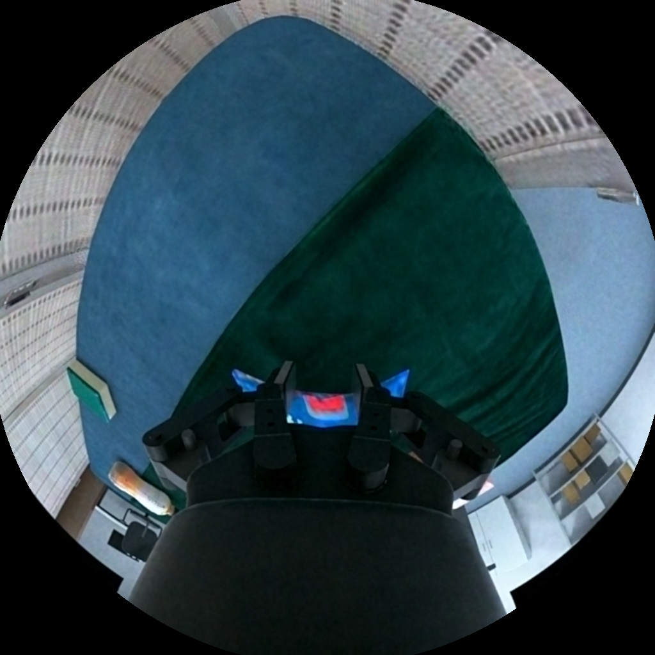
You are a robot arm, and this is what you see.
what is distance of the drink bottle at (128, 478) to the camera
Reply in plain English.
Answer:
The drink bottle at (128, 478) sits about 317 mm away.
Would the point at (137, 498) be more than 230 mm from the camera in this shot?
Answer:
Yes.
which is deeper the point at (329, 402) or the point at (226, 462)
Reply in plain English.
Answer:
The point at (329, 402) is the more distant one.
Estimate the distance between the camera and the point at (158, 439). Reply in plain English.
Answer:
About 62 mm from the camera.
Camera distance of the point at (75, 385)? Reply in plain English.
Answer:
I'd estimate 204 mm.
Estimate how far from the lens the point at (354, 451) is. Reply in plain English.
Answer:
The point at (354, 451) sits about 61 mm away.
